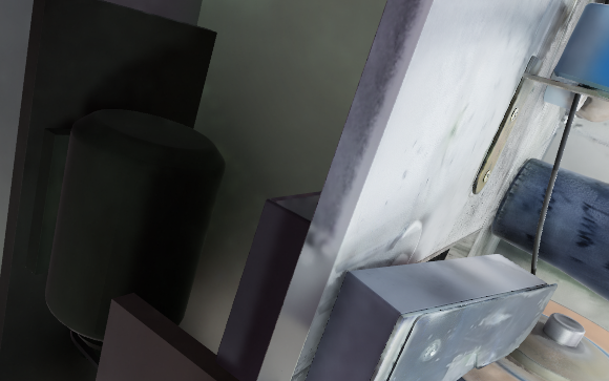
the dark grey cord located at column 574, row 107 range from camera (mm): 305
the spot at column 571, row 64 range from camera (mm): 252
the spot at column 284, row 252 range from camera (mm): 232
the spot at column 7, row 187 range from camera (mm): 905
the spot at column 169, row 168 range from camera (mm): 427
